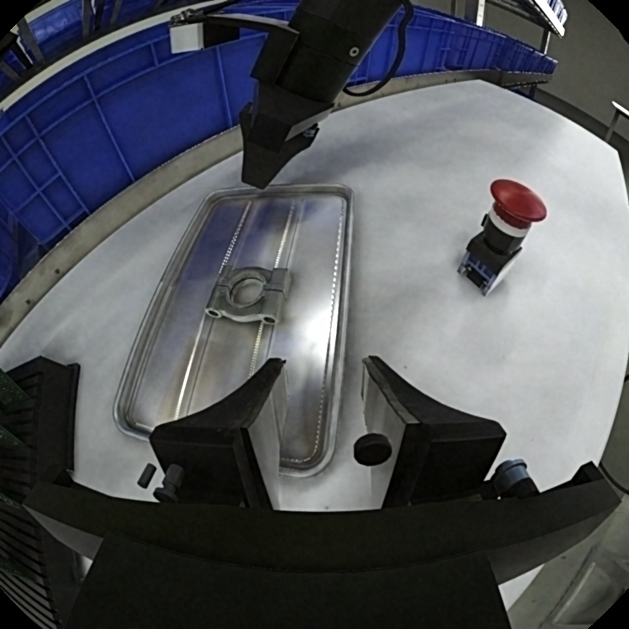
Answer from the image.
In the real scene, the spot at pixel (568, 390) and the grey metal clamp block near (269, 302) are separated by 8.5in, point to point.
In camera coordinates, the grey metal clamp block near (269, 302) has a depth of 6.9in.
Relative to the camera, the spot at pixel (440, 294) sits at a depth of 7.4in.
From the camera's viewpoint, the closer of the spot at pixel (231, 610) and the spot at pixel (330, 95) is the spot at pixel (231, 610).
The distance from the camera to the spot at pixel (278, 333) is 7.1in.
